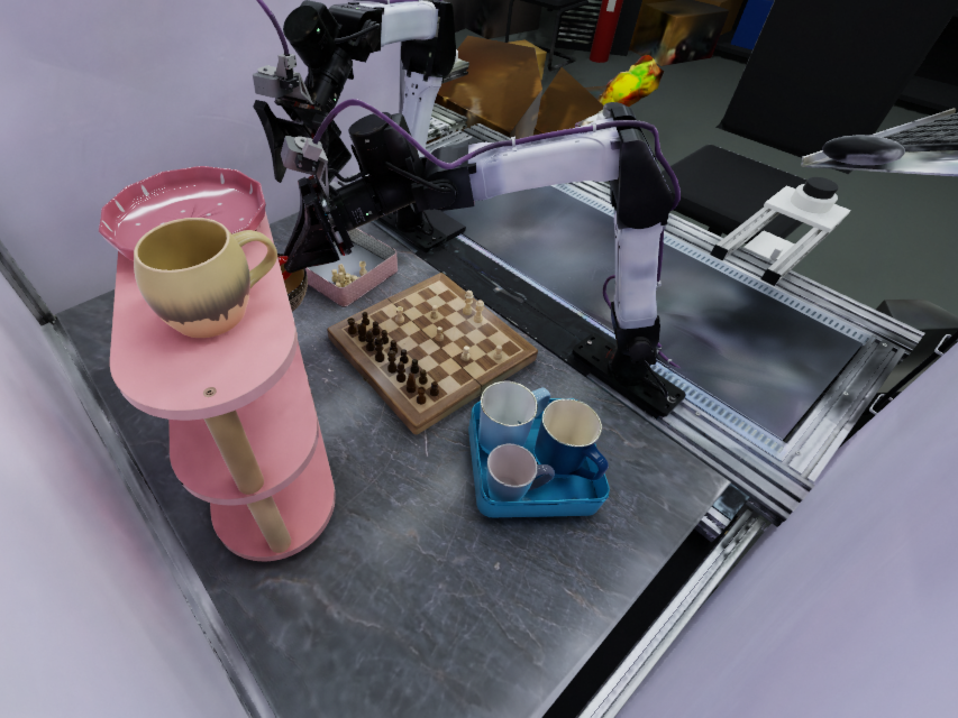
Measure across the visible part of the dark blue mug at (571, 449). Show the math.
Actual size ≈ 11.6 cm
Edges: (569, 476), (576, 400)
Apparent size = √((576 - 569)² + (476 - 400)²) = 76 px
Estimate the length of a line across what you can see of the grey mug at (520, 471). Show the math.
Actual size ≈ 7.4 cm
Edges: (520, 446), (520, 499)
Apparent size = 499 - 446 = 53 px
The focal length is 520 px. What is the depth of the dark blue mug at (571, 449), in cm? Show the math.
Distance from the camera = focal length × actual size / apparent size = 520 × 11.6 / 76 = 79.4 cm
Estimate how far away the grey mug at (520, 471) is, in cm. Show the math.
Distance from the camera = focal length × actual size / apparent size = 520 × 7.4 / 53 = 72.6 cm
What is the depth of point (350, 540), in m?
0.755
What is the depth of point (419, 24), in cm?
92.6
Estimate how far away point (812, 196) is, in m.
1.228
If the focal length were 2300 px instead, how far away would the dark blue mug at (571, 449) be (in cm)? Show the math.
Distance from the camera = focal length × actual size / apparent size = 2300 × 11.6 / 76 = 351.1 cm
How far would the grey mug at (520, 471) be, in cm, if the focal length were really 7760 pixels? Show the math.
Distance from the camera = focal length × actual size / apparent size = 7760 × 7.4 / 53 = 1083.5 cm
